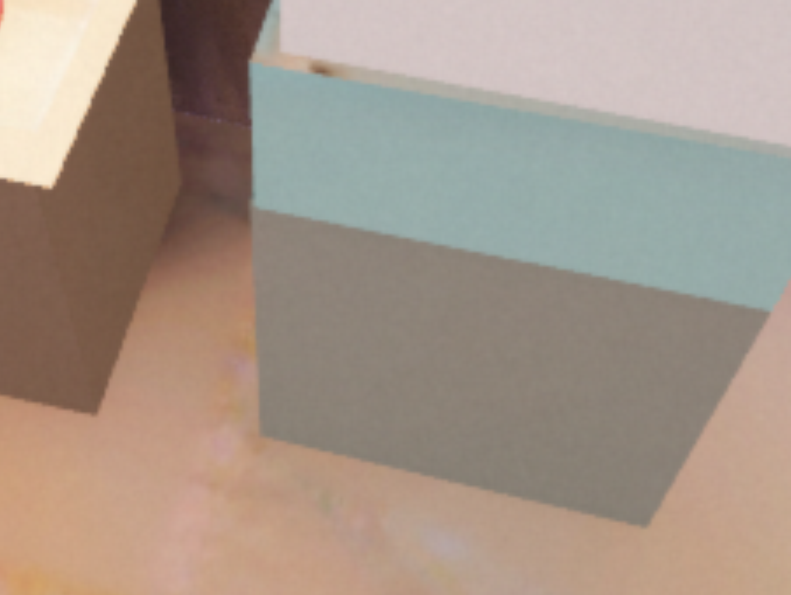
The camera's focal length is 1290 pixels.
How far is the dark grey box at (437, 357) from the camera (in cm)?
92.6
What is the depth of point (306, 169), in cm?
80.2
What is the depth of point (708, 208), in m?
0.730
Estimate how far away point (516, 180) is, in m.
0.756
